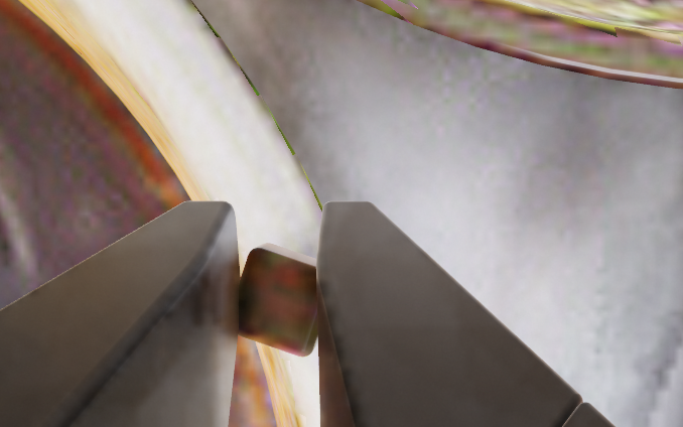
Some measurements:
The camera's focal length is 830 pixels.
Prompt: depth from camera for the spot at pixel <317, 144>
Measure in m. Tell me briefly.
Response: 0.158 m, roughly.

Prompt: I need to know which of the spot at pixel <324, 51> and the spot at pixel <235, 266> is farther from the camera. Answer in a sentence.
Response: The spot at pixel <324, 51> is the farther one.

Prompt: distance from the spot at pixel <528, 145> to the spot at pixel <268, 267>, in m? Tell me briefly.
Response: Looks like 0.096 m.

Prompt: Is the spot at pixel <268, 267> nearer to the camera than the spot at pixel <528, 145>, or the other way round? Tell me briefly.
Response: The spot at pixel <268, 267>, it seems.

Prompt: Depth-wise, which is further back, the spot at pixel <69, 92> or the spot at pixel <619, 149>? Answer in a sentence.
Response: The spot at pixel <619, 149> lies farther out.

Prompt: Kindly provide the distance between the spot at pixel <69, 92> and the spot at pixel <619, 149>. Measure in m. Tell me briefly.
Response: ~0.098 m

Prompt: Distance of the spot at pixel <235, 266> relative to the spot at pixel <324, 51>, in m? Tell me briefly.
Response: Looks like 0.093 m.

